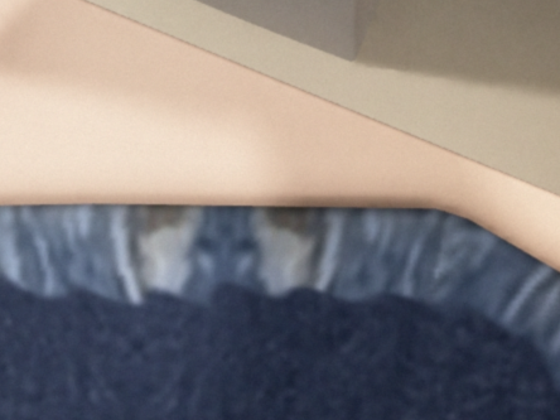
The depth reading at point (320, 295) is 234 mm.
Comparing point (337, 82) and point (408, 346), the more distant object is point (337, 82).
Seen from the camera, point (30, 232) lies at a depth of 237 mm.
